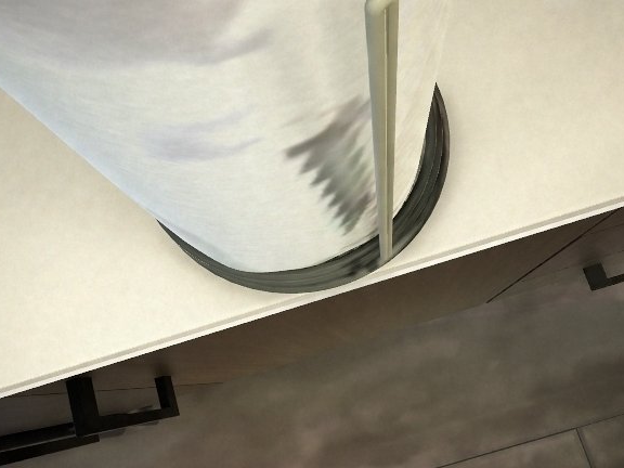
Please report the distance between the lens and point (247, 143). [metres] Roughly is fine.
Answer:
The camera is 0.17 m from point (247, 143).
Quick one: depth of point (457, 392)? [metres] Roughly is fine.
Answer:
Around 1.17 m.
Along the viewing direction, how far away is point (505, 1)? [metres] Roughly is fine.
Answer:
Depth: 0.38 m.
Which is closer to where the photo was taken from, point (139, 238) or point (174, 463)?
Answer:
I'd say point (139, 238).
What distance is point (519, 27) from the camera at? [metres] Roughly is fine.
Answer:
It's roughly 0.38 m from the lens.
